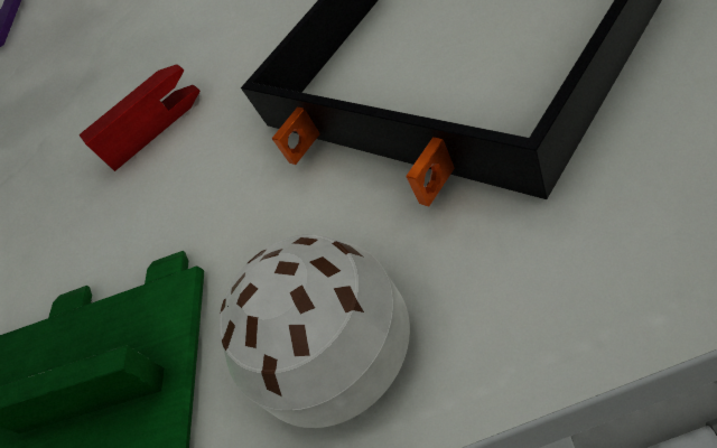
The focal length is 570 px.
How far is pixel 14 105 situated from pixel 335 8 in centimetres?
24.1

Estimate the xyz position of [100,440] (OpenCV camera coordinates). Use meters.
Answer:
(-0.079, 0.066, 0.172)

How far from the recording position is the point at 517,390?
13.8 cm

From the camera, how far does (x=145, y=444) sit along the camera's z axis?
6.51 inches

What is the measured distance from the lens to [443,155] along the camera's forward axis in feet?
0.57

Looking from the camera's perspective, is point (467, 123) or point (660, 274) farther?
point (467, 123)

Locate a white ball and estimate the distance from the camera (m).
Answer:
[322, 305], 0.129 m

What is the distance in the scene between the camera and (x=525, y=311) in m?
0.15

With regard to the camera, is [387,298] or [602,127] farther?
[602,127]

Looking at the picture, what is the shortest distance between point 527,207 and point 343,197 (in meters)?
0.06

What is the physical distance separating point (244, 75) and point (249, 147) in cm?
5.4

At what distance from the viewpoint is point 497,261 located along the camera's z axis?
6.35 inches

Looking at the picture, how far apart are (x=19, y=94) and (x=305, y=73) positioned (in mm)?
235

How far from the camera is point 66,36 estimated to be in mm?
399

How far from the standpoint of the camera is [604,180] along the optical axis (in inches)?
6.43

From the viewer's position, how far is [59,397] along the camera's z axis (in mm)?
170

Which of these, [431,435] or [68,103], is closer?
[431,435]

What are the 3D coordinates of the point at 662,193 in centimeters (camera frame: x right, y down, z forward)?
(8.3, -0.8, 15.4)
